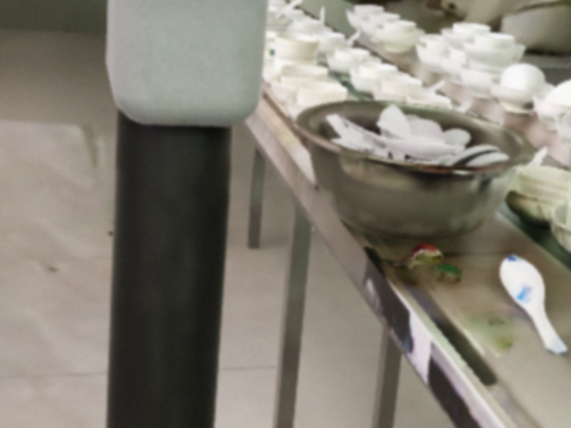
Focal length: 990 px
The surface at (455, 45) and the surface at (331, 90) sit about 0.49 m from each other.
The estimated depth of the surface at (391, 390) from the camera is 2.10 m.
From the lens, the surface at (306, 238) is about 1.94 m away.
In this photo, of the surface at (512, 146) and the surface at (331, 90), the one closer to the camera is the surface at (512, 146).
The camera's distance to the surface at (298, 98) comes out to 1.38 m.
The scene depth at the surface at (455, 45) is 1.82 m.
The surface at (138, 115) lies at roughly 1.01 m from the camera.
